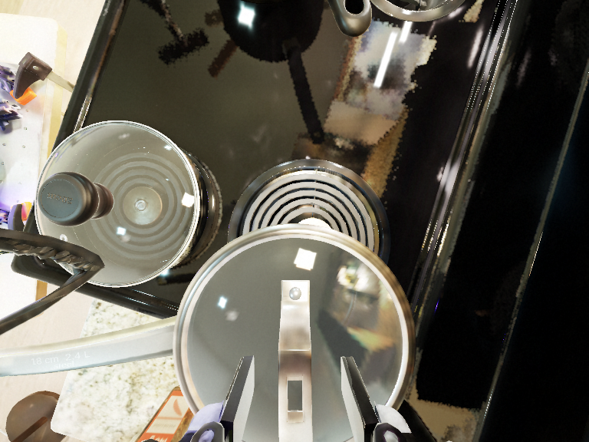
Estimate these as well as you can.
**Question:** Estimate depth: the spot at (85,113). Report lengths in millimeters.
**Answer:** 250 mm

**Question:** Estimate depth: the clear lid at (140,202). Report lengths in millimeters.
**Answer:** 198 mm

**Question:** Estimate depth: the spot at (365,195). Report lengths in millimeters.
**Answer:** 255 mm

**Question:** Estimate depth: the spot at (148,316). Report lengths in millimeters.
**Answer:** 303 mm

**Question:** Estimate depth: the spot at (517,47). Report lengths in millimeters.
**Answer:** 242 mm

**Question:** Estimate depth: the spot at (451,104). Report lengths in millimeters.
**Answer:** 260 mm

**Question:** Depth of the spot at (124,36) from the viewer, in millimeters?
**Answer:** 253 mm

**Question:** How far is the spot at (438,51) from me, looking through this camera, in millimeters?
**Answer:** 261 mm

